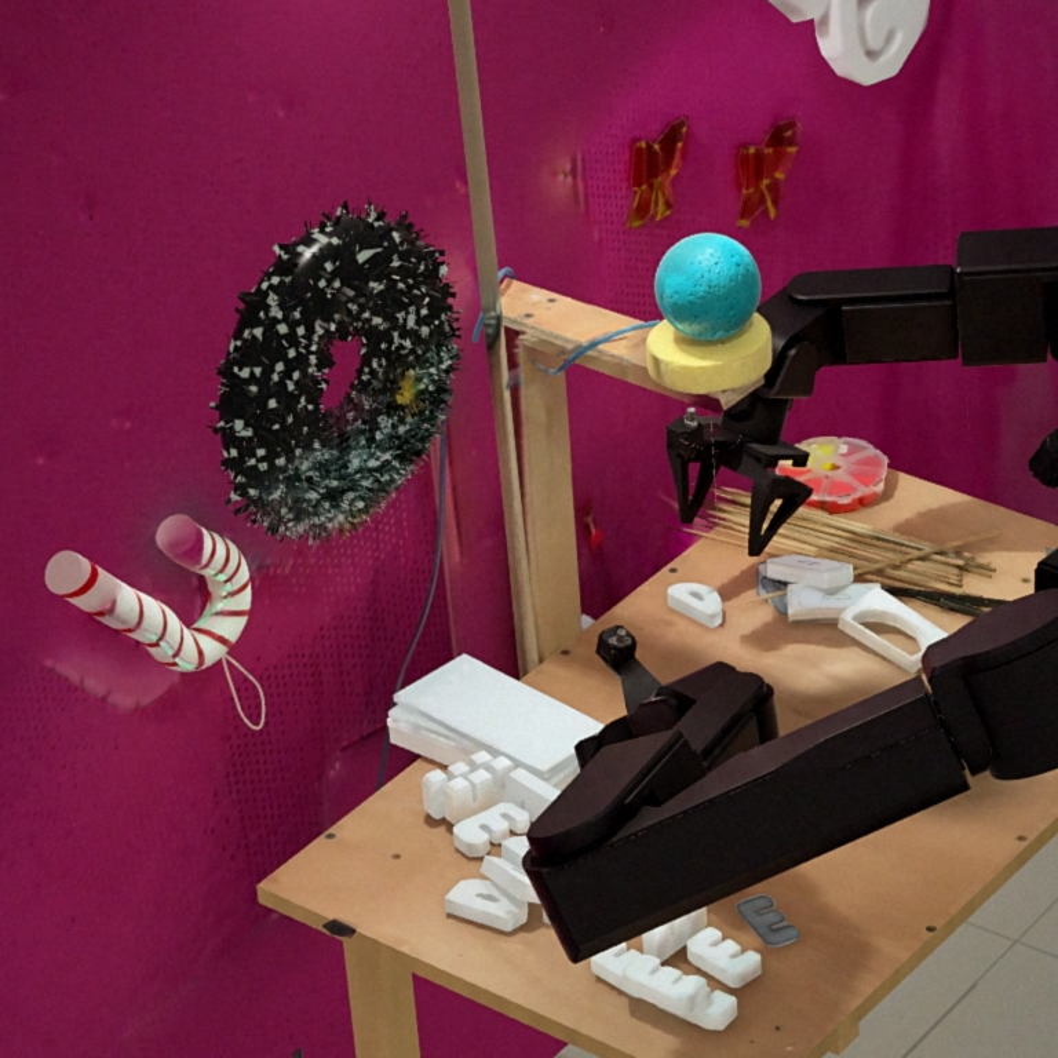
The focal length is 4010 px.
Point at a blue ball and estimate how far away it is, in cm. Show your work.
Pixel: (706, 301)
Edges: (670, 249), (745, 323)
Size in the image = sqrt((745 - 670)**2 + (323 - 249)**2) = 105 px
Physical size ~ 8.8 cm
Depth = focal length * physical size / size in the image = 4010 * 8.8 / 105 = 336.1 cm
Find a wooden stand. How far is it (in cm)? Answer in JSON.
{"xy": [547, 616], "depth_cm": 366.0}
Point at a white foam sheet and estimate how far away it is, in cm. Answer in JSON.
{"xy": [453, 706], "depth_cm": 355.3}
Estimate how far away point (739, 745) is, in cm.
321.3
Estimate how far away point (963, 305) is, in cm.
356.4
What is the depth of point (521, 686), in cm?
357.2
